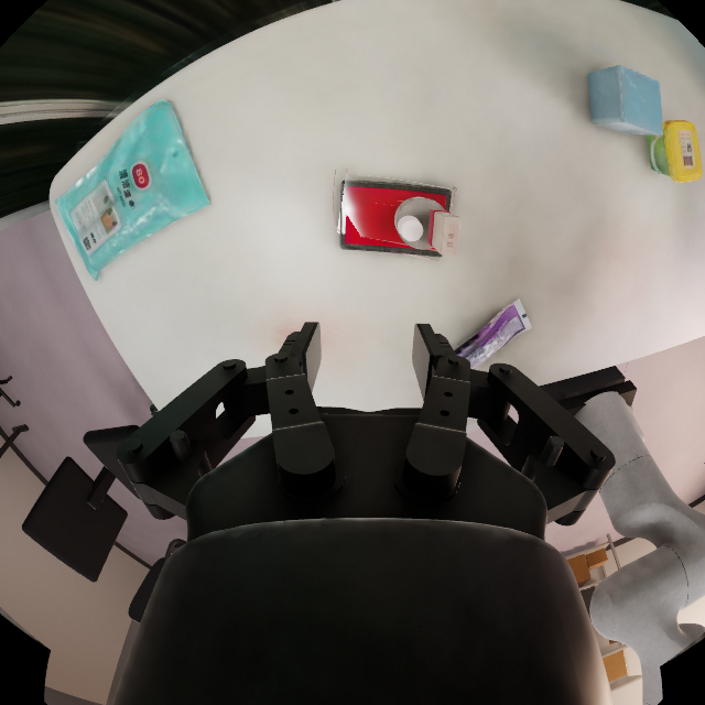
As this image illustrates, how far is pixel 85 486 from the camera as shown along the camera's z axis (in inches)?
37.39

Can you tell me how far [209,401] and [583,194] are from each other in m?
0.451

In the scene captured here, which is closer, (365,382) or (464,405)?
(464,405)

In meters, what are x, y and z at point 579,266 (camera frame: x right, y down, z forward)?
(0.311, -0.118, 0.351)

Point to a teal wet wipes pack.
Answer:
(147, 193)

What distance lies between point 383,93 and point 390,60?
0.142 ft

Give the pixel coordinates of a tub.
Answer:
(657, 154)

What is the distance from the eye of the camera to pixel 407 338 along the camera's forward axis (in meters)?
0.436

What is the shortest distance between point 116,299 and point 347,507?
1.818ft

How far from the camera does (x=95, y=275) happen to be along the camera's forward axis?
400 millimetres

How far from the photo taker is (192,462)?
3.02 inches

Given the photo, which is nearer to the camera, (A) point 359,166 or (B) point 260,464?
(B) point 260,464

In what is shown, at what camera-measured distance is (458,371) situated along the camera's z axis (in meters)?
0.106

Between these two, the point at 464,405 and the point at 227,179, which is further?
the point at 227,179

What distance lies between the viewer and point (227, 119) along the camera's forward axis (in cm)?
28.9

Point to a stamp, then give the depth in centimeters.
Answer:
(442,220), 24.2 centimeters

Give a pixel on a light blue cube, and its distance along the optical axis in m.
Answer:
[617, 105], 0.186 m

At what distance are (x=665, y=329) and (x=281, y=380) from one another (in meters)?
0.653

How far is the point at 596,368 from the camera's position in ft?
1.433

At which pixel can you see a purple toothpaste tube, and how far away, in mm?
(492,333), 401 mm

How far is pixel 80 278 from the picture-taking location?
16.18 inches

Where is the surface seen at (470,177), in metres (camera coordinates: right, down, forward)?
(0.136, -0.200, 0.313)

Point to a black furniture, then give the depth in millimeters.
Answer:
(80,521), 862 millimeters
